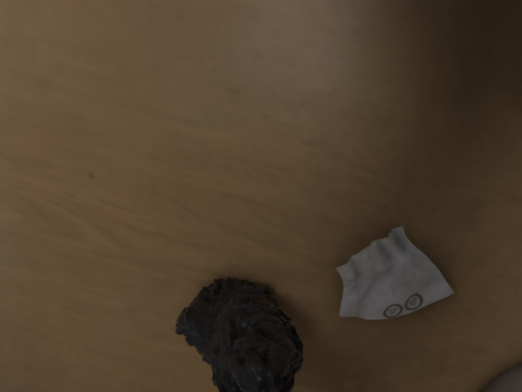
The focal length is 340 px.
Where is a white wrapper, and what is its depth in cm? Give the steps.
Pixel: (386, 286)
Edge pixels: (339, 314), (428, 257)
Size in pixels = √((428 − 339)² + (314 − 257)²) = 106 px
Actual size ≈ 9.2 cm
Distance = focal length × actual size / size in pixels = 340 × 9.2 / 106 = 29.5 cm
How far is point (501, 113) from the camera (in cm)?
28.1
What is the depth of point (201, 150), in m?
0.335
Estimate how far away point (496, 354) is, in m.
0.345
